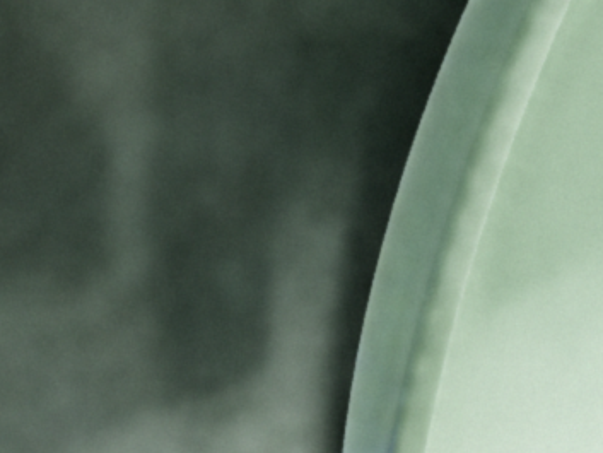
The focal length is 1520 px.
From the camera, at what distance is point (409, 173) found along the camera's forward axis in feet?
0.363

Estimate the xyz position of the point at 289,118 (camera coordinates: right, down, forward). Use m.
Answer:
(-0.001, -0.009, 0.124)

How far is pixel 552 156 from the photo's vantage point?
0.446ft

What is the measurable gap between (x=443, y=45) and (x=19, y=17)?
0.132 ft

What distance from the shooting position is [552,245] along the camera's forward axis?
13.9 cm

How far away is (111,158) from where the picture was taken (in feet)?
0.377

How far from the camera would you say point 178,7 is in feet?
0.376

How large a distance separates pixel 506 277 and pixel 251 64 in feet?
0.109

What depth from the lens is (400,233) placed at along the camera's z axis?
0.355ft

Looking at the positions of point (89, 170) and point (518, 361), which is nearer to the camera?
point (89, 170)

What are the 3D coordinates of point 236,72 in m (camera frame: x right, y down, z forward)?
(-0.005, -0.012, 0.119)

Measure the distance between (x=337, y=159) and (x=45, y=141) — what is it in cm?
2.7

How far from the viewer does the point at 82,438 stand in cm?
12.1

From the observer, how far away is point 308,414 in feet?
0.441

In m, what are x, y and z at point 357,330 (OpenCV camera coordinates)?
(0.005, 0.009, 0.135)

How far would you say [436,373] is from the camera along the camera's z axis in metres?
0.102
